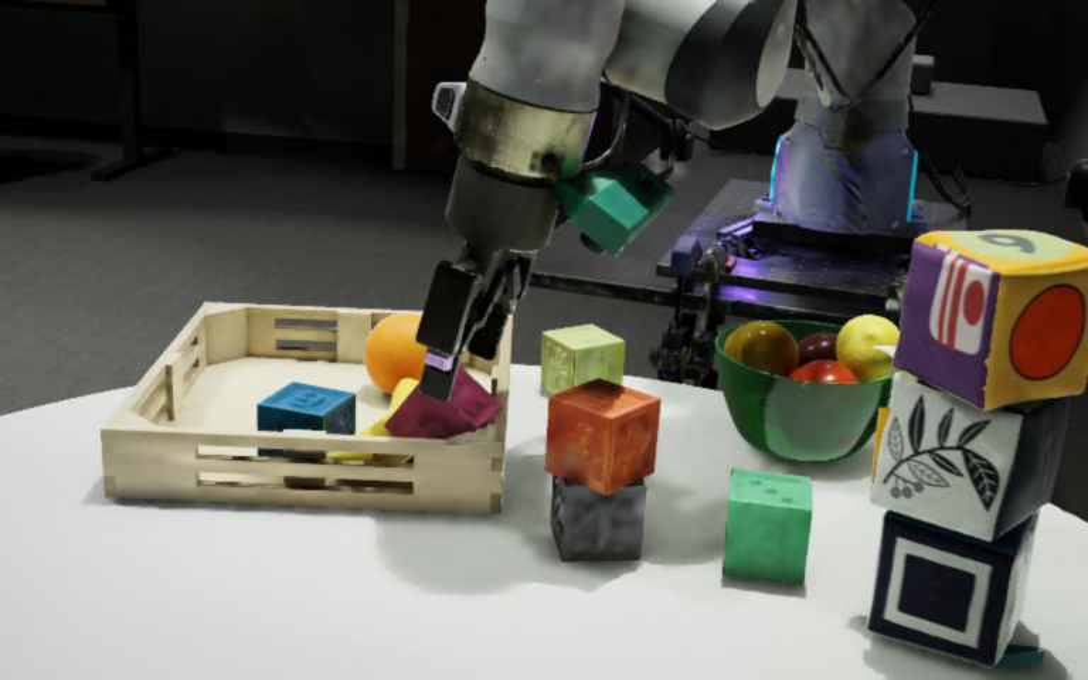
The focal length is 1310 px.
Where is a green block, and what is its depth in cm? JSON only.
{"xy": [782, 512], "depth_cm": 83.8}
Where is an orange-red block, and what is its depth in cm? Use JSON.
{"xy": [602, 456], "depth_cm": 83.8}
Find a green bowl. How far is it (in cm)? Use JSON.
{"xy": [772, 427], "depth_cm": 101.0}
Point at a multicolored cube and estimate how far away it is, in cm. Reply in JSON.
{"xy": [976, 343], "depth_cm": 70.5}
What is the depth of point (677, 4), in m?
0.86
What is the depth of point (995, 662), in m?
0.76
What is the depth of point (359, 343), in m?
1.19
